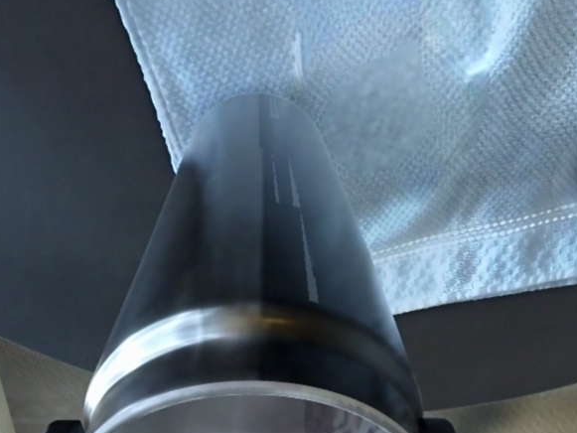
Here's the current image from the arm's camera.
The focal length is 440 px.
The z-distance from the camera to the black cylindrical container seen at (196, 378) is 73 millimetres.
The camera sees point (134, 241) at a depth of 339 millimetres.
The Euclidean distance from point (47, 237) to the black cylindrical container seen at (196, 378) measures 312 millimetres.
